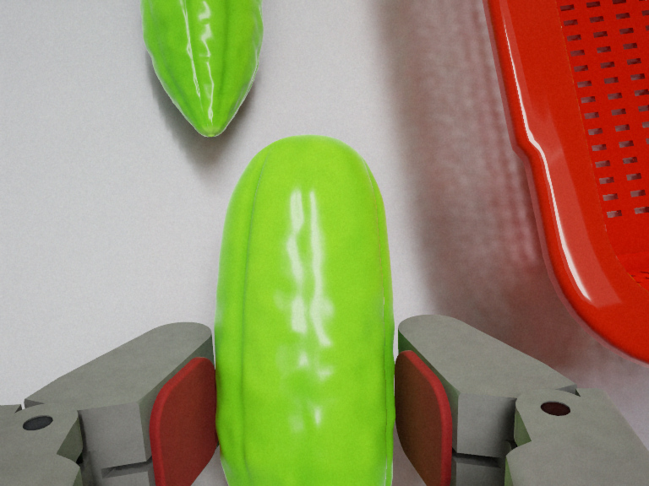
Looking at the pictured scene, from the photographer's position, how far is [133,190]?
27.8 cm

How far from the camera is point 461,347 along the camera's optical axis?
168 millimetres

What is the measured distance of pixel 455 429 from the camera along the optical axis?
150 millimetres

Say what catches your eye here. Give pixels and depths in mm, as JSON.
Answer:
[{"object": "green bitter melon", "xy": [337, 319], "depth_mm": 161}]

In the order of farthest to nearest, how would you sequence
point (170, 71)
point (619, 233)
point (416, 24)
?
point (416, 24) > point (619, 233) > point (170, 71)

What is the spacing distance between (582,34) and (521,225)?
90 millimetres

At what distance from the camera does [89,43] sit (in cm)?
29.1

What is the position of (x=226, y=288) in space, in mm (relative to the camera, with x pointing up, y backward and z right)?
(-12, -171, -26)

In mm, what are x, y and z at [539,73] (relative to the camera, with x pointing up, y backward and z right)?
(45, -172, 57)

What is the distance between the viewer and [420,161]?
0.280 m

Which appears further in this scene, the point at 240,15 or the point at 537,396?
the point at 240,15

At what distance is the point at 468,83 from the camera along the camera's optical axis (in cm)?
28.7

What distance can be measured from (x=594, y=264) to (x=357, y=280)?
2.34 inches

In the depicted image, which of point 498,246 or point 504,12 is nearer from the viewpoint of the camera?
point 504,12

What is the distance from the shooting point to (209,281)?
271 millimetres

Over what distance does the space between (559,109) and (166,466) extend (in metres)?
0.134

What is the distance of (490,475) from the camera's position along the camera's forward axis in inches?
5.90

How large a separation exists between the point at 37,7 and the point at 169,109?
0.079 m
